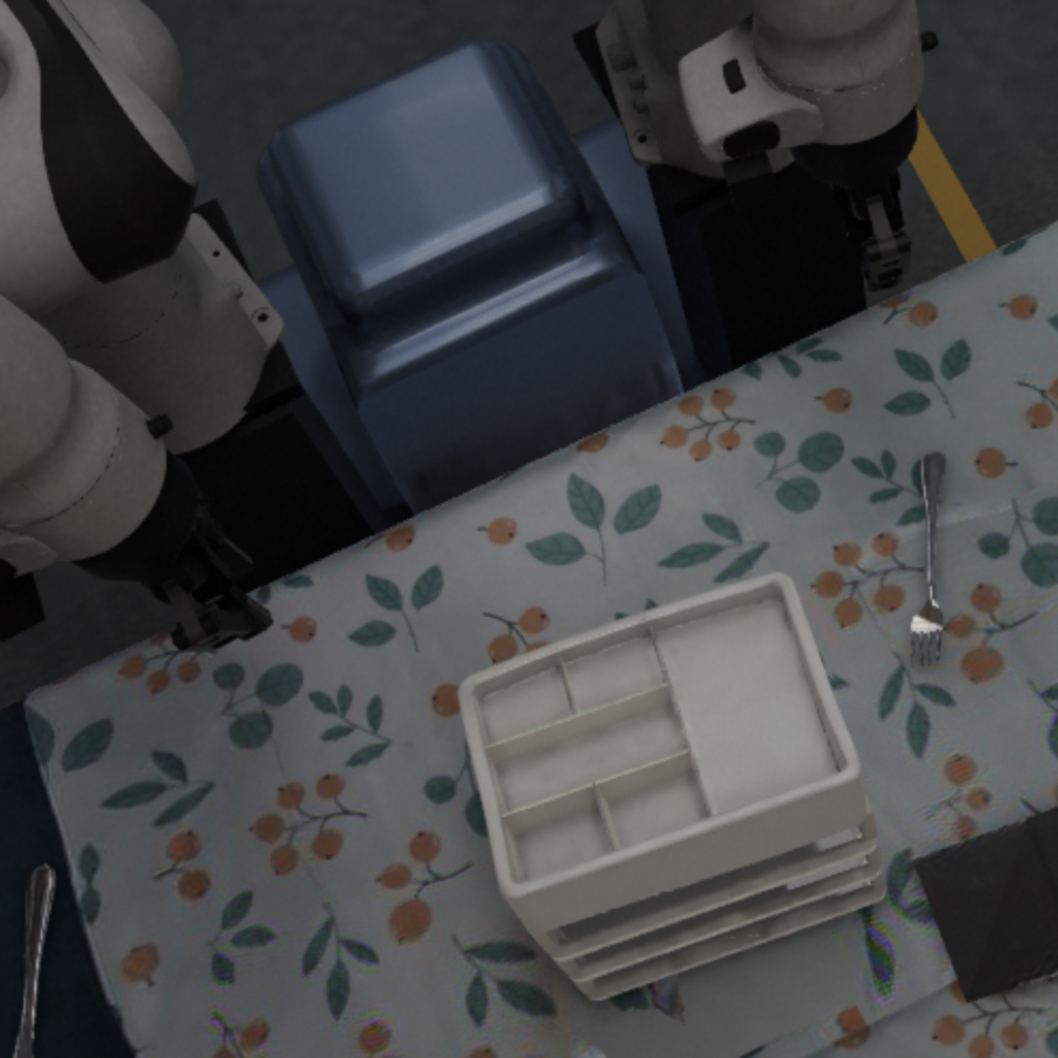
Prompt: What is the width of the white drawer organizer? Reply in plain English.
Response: The white drawer organizer measures 0.21 m across.

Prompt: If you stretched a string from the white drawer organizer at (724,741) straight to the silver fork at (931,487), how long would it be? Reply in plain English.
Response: As the crow flies, the white drawer organizer at (724,741) to the silver fork at (931,487) is 0.34 m.

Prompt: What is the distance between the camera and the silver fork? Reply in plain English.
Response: Seen from the camera, the silver fork lies at a depth of 1.44 m.

